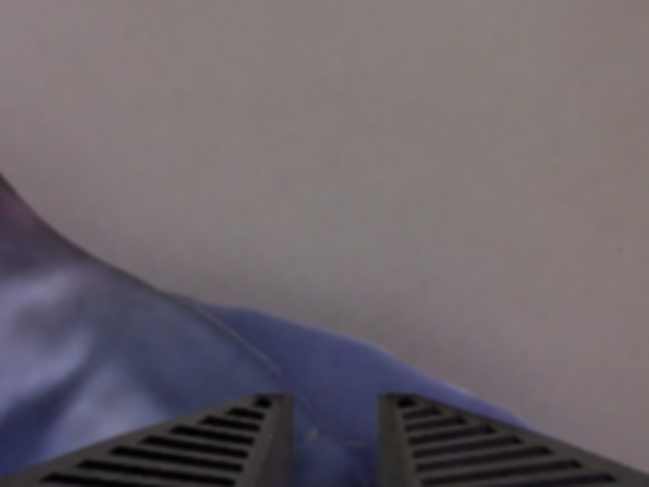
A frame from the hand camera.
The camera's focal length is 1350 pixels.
The surface at <51, 280> or the surface at <282, 416>: which one is nearer the camera? Answer in a sentence. -> The surface at <282, 416> sits closer.
Let me know the depth of the surface at <99, 299>. Answer in a sentence. -> That's 187 mm.
Depth reading at the surface at <29, 318>? Answer in a sentence. -> I'd estimate 186 mm.
